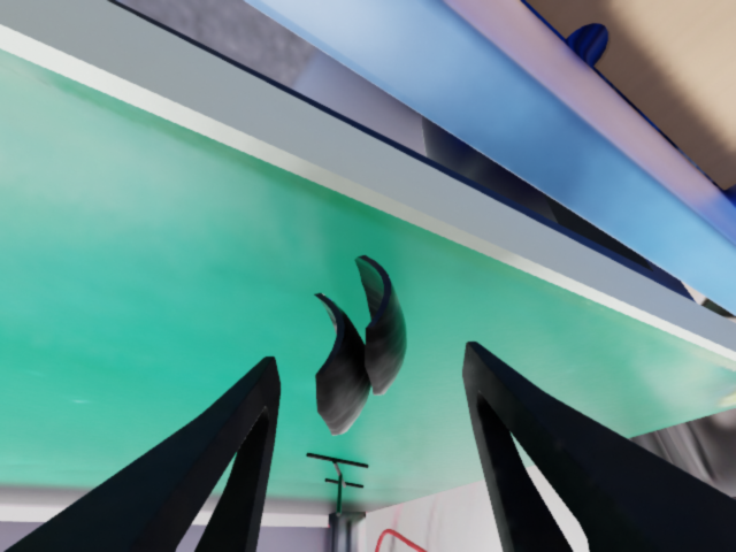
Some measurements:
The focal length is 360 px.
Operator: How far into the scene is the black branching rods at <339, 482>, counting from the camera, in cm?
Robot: 33.8cm.
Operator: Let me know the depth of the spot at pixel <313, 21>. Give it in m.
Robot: 0.066m.
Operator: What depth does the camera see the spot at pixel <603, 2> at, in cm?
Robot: 18.4cm.
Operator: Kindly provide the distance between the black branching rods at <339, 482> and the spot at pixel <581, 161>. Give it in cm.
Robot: 34.1cm.
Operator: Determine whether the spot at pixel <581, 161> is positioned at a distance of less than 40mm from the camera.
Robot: No.
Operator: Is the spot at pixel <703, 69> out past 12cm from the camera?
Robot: Yes.
